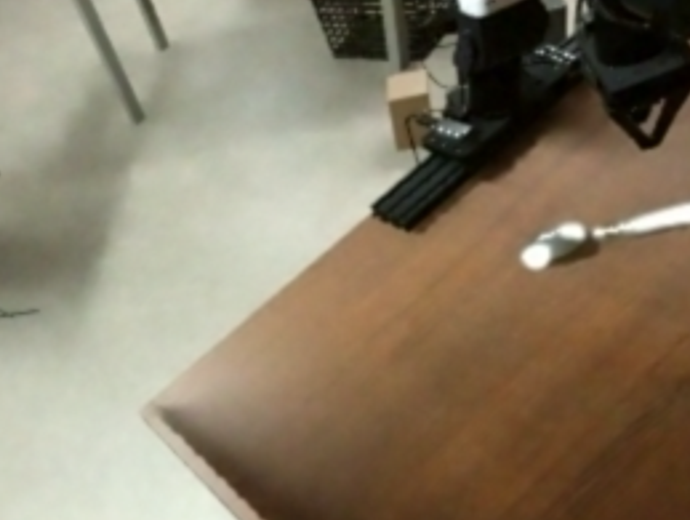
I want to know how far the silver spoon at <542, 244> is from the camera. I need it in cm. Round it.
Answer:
around 82 centimeters
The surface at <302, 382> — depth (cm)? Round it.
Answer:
around 76 centimeters
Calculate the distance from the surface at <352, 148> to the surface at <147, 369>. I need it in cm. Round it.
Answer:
around 96 centimeters
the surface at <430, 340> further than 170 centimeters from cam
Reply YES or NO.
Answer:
NO
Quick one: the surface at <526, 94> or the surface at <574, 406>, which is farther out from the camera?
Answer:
the surface at <526, 94>
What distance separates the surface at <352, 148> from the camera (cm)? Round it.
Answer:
around 230 centimeters
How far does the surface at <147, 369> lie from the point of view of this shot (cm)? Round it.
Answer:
around 181 centimeters
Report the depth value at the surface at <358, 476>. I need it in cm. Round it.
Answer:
around 67 centimeters
